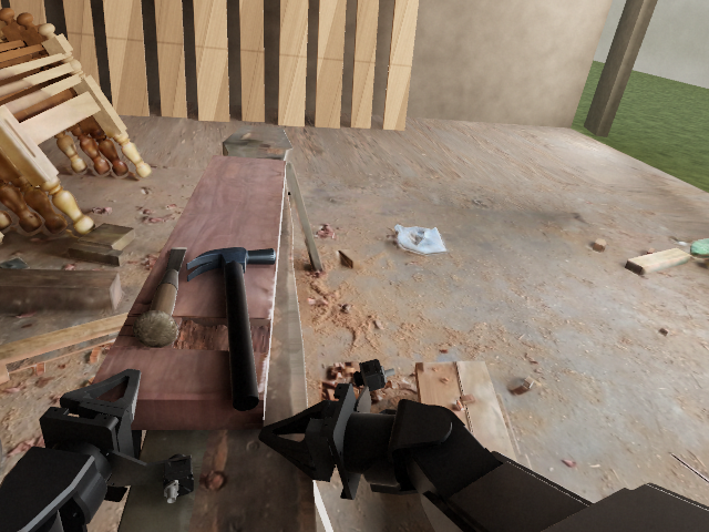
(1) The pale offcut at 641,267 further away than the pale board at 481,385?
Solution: yes
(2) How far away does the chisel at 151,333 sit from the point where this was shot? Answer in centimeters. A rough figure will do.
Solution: 55 cm
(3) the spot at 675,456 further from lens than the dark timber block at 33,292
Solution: no
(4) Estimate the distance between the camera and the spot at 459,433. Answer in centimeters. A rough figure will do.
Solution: 43 cm
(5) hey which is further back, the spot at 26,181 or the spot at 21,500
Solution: the spot at 26,181
